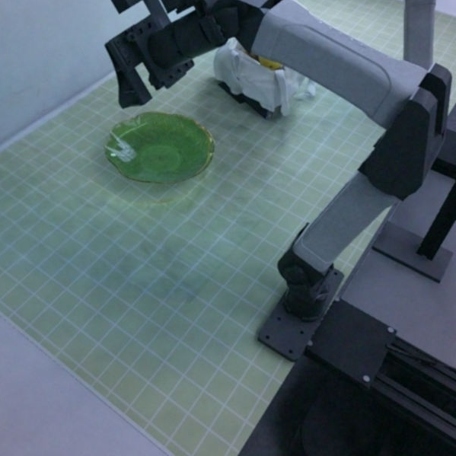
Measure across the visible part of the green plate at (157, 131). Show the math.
Real span ≈ 22.7 cm
Edge pixels: (107, 141), (213, 154)
Span in pixels = √((213 − 107)² + (154 − 141)²) = 107 px
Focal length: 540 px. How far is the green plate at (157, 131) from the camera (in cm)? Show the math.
Distance from the camera = focal length × real span ÷ span in pixels = 540 × 22.7 ÷ 107 = 114.6 cm
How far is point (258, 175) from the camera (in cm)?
112.8
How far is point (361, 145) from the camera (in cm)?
121.3
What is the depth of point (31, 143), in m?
1.183
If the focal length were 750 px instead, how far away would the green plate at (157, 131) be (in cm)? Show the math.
Distance from the camera = focal length × real span ÷ span in pixels = 750 × 22.7 ÷ 107 = 159.1 cm
